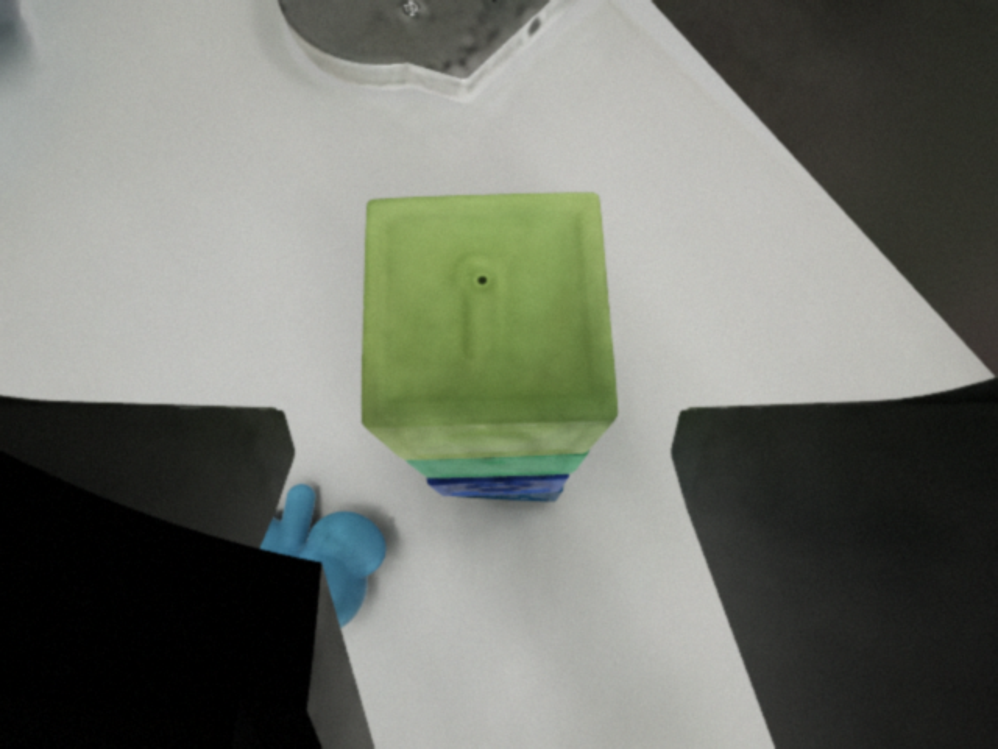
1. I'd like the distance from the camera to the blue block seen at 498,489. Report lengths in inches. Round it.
11 inches
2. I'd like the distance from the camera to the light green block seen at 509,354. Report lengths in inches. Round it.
5 inches
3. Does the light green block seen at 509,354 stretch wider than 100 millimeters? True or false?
false
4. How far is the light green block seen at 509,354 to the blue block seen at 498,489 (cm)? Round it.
14 centimeters
